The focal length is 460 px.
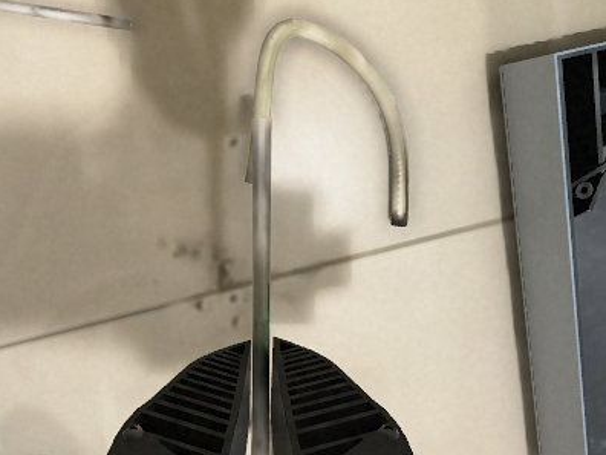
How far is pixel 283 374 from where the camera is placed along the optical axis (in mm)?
113

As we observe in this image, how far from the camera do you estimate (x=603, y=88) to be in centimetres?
17.2

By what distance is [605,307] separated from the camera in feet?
0.695

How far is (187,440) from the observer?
0.309 ft

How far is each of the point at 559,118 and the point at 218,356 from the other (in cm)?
12.7

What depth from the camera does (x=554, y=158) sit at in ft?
0.525

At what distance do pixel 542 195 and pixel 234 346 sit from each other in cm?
12.2

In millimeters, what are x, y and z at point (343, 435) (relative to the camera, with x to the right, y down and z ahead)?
(8, 44, 98)

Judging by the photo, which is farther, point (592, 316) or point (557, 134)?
point (592, 316)

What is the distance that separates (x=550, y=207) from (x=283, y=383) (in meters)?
0.117

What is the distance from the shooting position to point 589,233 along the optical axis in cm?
20.3

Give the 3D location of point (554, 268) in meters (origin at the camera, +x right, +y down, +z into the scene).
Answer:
(0.089, 0.015, 0.176)

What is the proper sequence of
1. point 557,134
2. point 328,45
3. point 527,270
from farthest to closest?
point 527,270 → point 328,45 → point 557,134

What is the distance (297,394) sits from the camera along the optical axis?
106 mm

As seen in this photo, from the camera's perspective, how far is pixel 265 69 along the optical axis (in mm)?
176

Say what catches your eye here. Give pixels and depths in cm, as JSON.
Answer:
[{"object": "beige tube", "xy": [280, 28], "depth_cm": 17.3}, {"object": "long thin metal rod", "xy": [91, 17], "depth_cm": 16.8}]

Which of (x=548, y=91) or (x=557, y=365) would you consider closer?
(x=548, y=91)

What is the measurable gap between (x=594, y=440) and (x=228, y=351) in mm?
199
